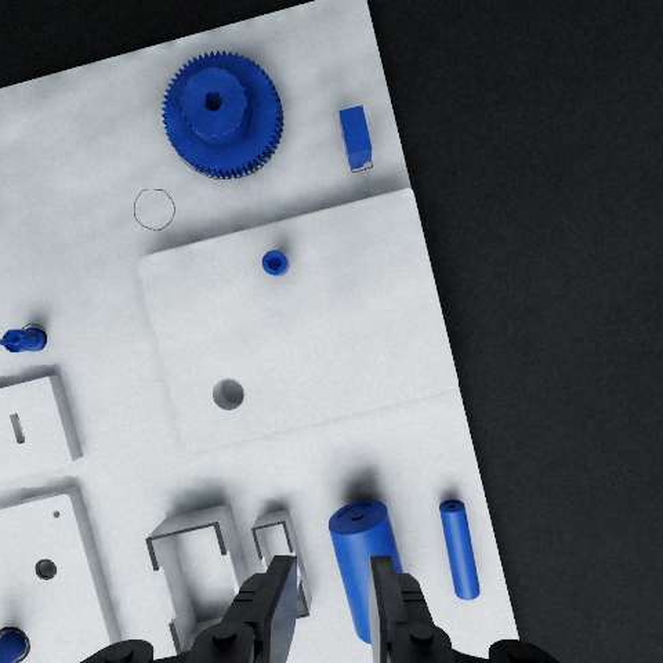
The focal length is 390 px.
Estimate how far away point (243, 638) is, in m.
0.08
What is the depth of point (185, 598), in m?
0.22
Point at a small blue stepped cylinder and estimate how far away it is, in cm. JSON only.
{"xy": [36, 336], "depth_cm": 21.8}
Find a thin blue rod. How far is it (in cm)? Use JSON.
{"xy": [460, 528], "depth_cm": 20.9}
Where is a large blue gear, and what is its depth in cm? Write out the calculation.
Pixel: (225, 140)
Endpoints: (178, 69), (266, 157)
Span in the image = √((266 - 178)² + (157 - 69)²) = 124 px
Actual span ≈ 6.2 cm
Distance = focal length · actual span / span in the image = 390 · 6.2 / 124 = 19.5 cm
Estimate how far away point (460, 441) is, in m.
0.22
